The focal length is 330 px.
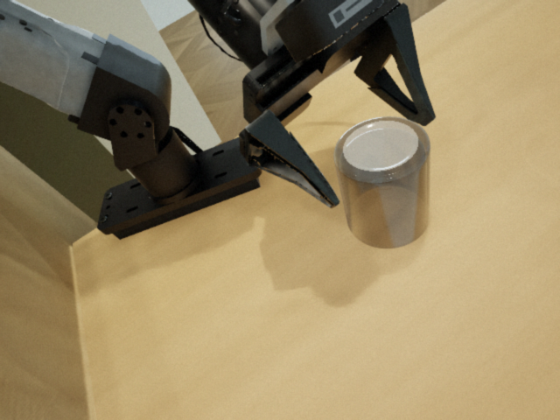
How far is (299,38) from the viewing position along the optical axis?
0.168 m

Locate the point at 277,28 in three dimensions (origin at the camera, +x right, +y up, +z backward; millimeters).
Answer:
(-1, 97, -177)

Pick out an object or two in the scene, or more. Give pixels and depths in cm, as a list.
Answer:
- translucent cup (376, 186): 22.4 cm

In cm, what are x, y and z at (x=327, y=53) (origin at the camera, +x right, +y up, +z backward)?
(3.1, 10.3, -21.7)

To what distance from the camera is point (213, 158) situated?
15.26 inches

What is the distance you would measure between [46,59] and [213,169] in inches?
6.91

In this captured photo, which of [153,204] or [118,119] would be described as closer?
[118,119]

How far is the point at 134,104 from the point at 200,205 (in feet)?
0.449

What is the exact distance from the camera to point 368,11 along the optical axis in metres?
0.158

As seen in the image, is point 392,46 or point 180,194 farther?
point 180,194

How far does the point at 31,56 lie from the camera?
0.797 feet

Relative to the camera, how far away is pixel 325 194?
227mm

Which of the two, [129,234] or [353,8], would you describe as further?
[129,234]

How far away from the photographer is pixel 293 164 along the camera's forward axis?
0.710ft

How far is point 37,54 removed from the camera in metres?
0.243

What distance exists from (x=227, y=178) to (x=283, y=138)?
0.160m

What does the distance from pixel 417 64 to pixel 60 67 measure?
0.866 feet

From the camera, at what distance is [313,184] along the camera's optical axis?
23.0cm
